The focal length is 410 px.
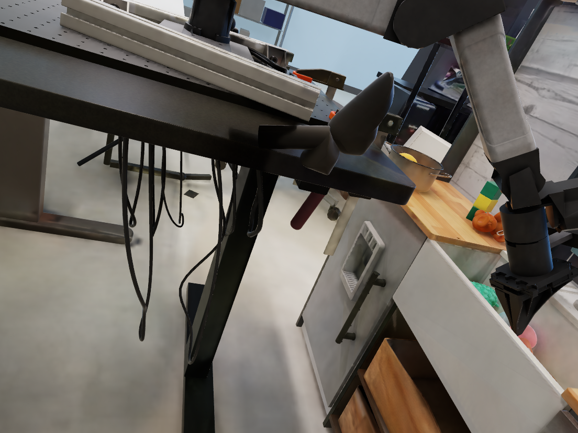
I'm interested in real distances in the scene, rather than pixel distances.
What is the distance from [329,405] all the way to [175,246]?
74.9 cm

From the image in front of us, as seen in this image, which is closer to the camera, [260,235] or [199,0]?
[199,0]

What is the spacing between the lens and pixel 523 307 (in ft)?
2.107

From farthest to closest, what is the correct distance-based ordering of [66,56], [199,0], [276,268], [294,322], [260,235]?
[260,235] → [276,268] → [294,322] → [199,0] → [66,56]

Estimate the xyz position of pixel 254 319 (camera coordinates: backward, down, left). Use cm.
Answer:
(-124.8, 31.4, 10.5)

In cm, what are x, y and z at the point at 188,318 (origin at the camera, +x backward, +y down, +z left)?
(-68.0, 17.0, 16.7)

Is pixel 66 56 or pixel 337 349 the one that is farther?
pixel 337 349

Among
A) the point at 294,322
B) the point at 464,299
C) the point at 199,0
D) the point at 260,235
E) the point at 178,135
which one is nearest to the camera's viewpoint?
the point at 178,135

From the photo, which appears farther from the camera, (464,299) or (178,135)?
(464,299)

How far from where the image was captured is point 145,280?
4.033ft

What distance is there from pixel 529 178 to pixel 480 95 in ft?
0.426

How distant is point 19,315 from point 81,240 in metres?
0.353

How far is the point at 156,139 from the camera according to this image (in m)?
0.395

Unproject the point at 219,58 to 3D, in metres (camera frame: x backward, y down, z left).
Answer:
(-0.512, -0.197, 0.087)

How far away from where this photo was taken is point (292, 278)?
1.505m

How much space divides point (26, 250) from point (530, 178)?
1246mm

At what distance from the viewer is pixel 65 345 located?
946 mm

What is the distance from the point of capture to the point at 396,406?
77.7 centimetres

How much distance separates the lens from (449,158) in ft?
3.528

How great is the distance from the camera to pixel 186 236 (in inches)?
59.27

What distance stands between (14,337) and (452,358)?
3.032 feet

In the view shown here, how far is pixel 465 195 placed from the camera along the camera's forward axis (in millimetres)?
1045

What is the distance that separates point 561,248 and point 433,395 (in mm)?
404
